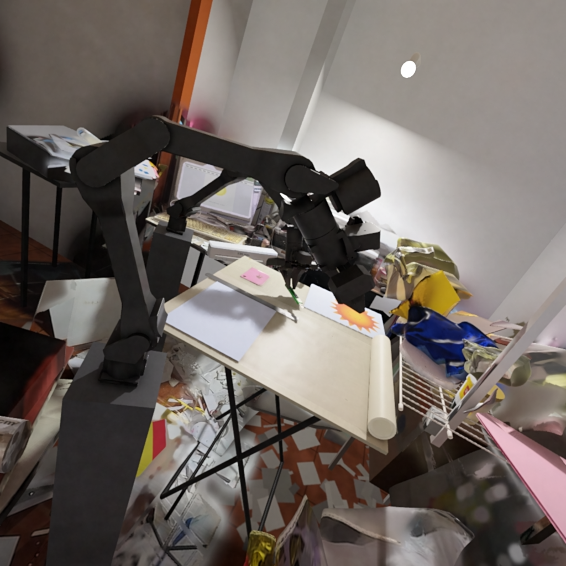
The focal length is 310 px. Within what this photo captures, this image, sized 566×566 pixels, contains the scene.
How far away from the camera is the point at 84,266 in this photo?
2143 mm

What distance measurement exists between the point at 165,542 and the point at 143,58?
6.923 feet

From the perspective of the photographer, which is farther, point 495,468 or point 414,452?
point 414,452

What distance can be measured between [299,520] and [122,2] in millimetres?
2239

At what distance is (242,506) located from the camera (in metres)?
1.209

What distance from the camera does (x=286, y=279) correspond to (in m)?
1.042

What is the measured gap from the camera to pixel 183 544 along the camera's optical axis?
1039mm

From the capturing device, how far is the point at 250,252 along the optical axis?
57.49 inches

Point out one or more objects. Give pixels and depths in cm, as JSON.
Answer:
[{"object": "pink sheet", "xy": [545, 467], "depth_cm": 52.8}, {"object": "white sheet", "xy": [237, 326], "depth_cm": 81.7}, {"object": "yellow sheet", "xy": [428, 290], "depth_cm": 94.2}]

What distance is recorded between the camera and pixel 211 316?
0.814 m

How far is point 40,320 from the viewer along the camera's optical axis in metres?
1.372

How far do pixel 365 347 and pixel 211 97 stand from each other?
1.651 metres

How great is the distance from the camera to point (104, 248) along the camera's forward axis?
203.5 cm

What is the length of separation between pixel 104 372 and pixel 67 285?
3.769ft

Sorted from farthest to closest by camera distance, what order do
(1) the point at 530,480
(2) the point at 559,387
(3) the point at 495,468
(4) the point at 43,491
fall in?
(4) the point at 43,491, (3) the point at 495,468, (2) the point at 559,387, (1) the point at 530,480

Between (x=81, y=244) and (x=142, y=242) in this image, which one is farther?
(x=81, y=244)

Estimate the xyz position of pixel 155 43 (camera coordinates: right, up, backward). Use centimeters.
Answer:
(-63.6, 119.2, -152.2)

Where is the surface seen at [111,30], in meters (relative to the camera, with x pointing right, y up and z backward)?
(-0.883, 1.301, -1.574)
